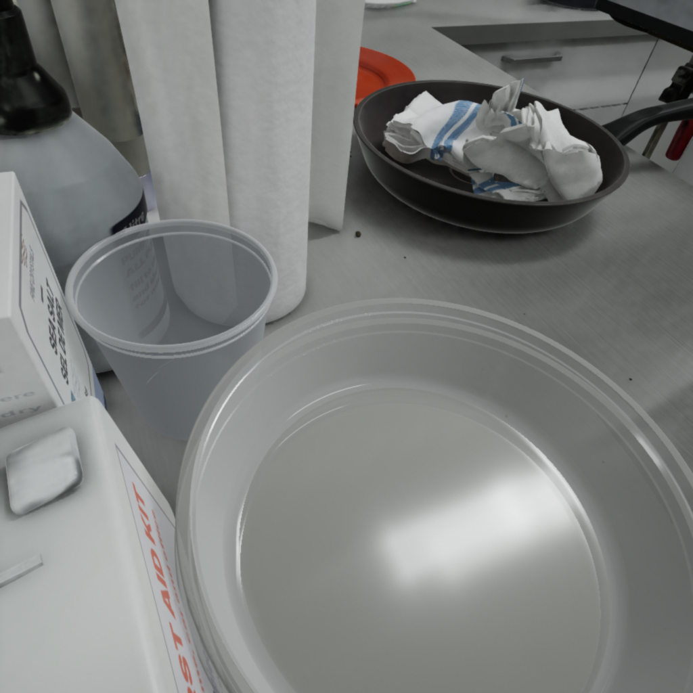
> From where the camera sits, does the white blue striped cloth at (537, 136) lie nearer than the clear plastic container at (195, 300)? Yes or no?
No
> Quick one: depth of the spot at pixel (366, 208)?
558 millimetres from the camera.
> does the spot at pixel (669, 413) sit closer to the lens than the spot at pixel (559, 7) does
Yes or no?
Yes
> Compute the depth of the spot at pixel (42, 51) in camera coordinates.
Its depth is about 451 millimetres.
